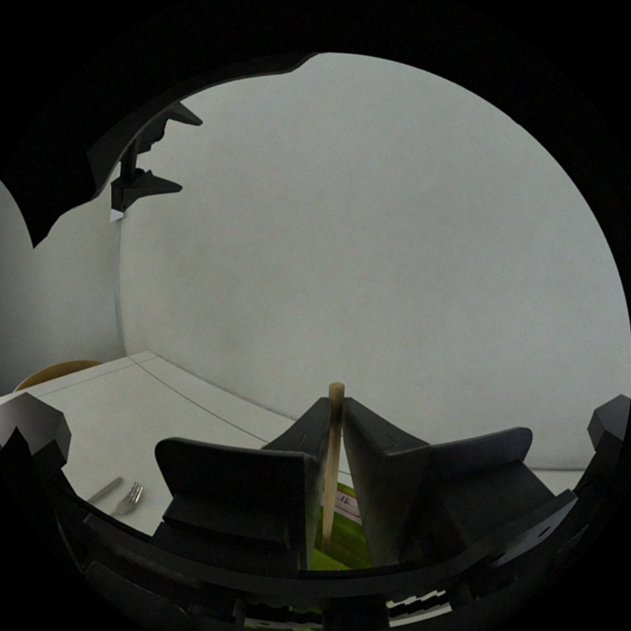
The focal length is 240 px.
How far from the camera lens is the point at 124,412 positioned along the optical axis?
378 millimetres

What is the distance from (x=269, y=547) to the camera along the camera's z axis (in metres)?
0.028

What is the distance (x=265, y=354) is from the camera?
48.1 cm

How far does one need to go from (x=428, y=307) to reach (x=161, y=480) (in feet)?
1.591

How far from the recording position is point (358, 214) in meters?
0.360

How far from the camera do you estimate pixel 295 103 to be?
1.200 ft

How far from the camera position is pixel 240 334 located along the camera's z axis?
0.503 metres

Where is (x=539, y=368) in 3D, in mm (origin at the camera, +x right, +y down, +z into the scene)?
(358, 81, 261)

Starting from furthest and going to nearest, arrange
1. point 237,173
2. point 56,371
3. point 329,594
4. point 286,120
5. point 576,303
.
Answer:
point 56,371
point 237,173
point 286,120
point 576,303
point 329,594

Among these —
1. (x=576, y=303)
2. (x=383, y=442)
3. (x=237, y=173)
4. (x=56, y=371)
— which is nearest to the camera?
(x=383, y=442)

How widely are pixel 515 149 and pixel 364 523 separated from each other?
0.479 m

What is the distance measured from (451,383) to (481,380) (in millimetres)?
52

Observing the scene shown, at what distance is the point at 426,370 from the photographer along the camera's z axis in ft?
1.147

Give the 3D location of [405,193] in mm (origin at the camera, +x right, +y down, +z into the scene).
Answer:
(138, -188, 322)

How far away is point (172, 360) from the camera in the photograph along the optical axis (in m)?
0.656

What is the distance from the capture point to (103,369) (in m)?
0.520

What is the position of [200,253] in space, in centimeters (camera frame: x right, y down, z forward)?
(-27.5, -15.1, 52.6)

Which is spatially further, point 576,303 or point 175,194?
point 175,194

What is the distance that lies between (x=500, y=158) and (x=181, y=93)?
0.439 meters

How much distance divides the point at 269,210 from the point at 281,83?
334mm

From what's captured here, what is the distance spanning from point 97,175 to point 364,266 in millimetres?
378

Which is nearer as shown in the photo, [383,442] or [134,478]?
[383,442]
